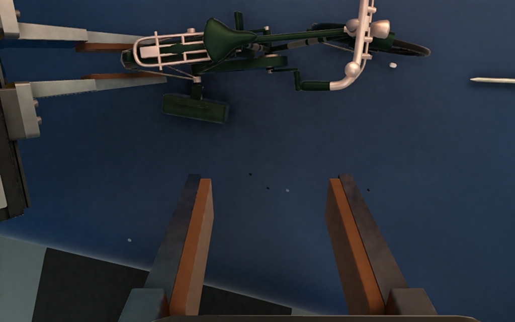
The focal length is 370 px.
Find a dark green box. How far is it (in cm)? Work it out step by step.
Pixel: (207, 107)
Edges: (163, 96), (229, 107)
Size in the image = √((229 − 163)² + (107 − 96)²) = 67 px
Physical size ≈ 4.5 cm
Distance = focal length × physical size / size in the image = 370 × 4.5 / 67 = 24.9 cm
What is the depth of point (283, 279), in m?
0.297
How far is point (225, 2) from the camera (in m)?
0.256
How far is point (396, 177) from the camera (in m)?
0.279
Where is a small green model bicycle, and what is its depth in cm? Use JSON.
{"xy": [225, 47], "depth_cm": 16.7}
